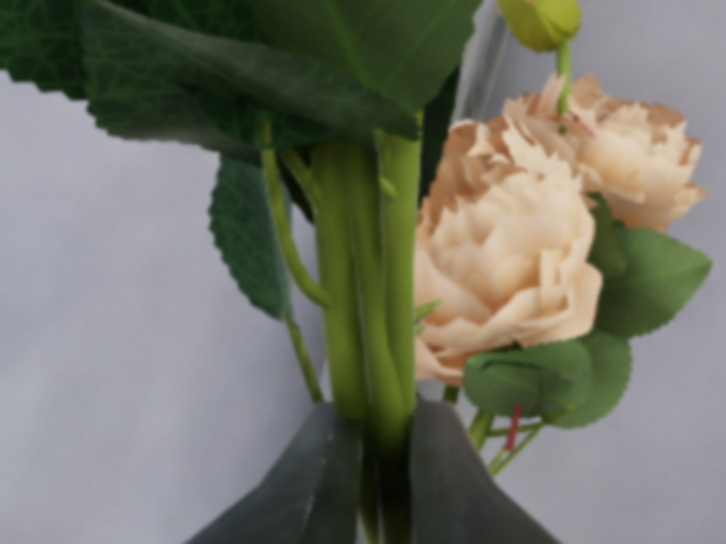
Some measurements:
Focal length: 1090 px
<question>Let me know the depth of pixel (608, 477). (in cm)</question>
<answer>47.9 cm</answer>
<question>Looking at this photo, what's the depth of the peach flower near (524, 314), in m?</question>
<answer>0.280 m</answer>
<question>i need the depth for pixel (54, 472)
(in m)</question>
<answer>0.423 m</answer>
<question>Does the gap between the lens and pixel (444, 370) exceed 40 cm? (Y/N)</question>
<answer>N</answer>
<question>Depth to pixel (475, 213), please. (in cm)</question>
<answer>27.5 cm</answer>
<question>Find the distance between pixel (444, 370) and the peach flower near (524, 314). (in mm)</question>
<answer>25 mm</answer>
